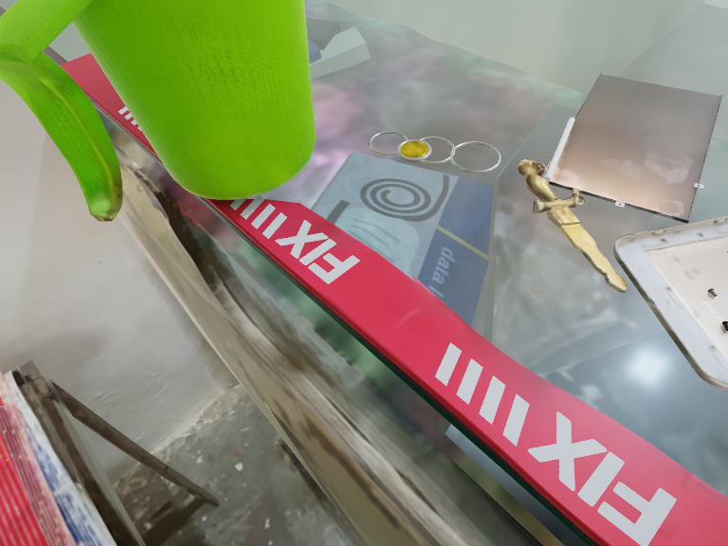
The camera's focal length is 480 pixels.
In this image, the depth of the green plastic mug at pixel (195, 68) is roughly 204 millimetres.
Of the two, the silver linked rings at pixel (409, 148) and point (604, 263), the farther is the silver linked rings at pixel (409, 148).
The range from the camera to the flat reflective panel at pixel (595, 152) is 276 millimetres.
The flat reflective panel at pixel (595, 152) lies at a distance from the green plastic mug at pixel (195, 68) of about 219 millimetres.
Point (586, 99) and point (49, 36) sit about 293 millimetres from each other.
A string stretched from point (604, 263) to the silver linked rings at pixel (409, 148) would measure 129 millimetres.
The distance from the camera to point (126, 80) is 214 millimetres.
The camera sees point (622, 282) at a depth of 213 millimetres.
